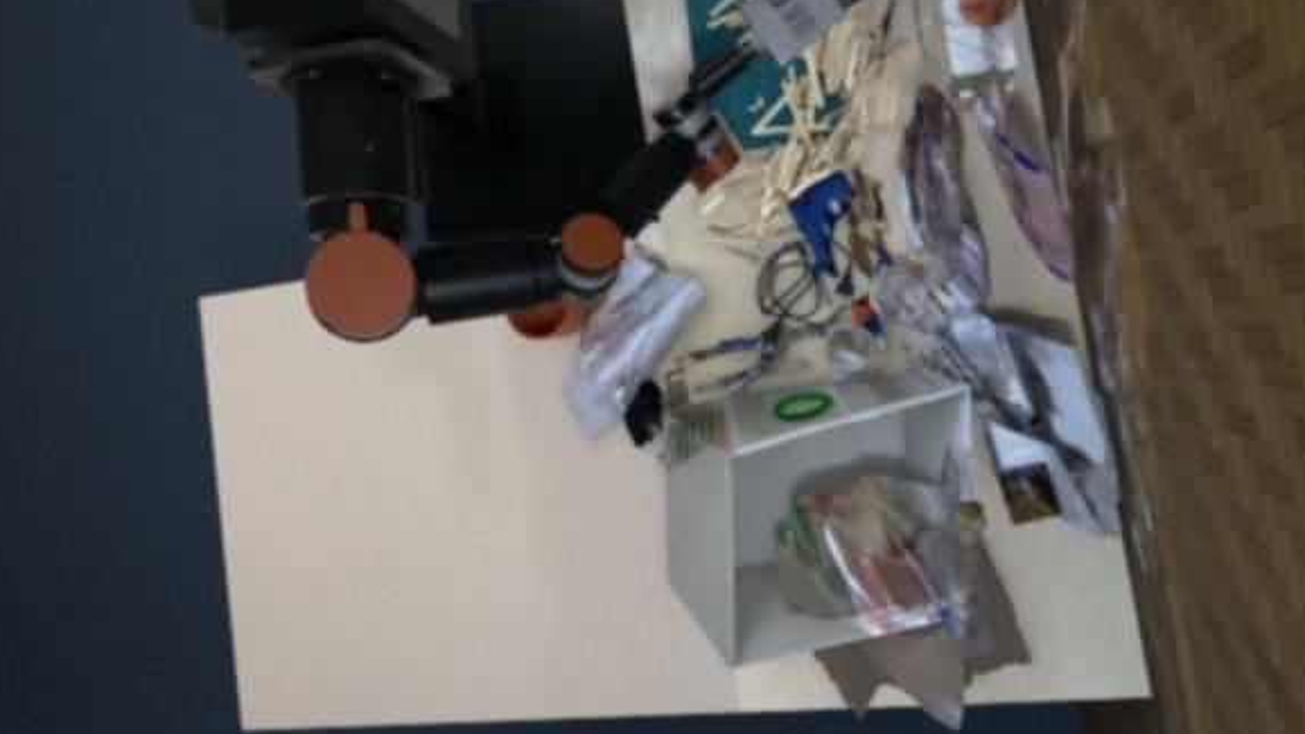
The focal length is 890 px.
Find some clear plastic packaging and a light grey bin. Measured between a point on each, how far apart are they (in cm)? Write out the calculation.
Clear plastic packaging: at (935, 172), depth ≈ 120.8 cm
Light grey bin: at (888, 507), depth ≈ 127.6 cm
Offset across the image ≈ 46.8 cm
Depth offset = 127.6 - 120.8 = 6.8 cm
Total distance = √(offset across the image² + depth offset²) = √(46.8² + 6.8²) = 47.3 cm
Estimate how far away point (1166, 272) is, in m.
0.926
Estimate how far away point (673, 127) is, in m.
1.282
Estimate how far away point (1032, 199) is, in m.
1.134
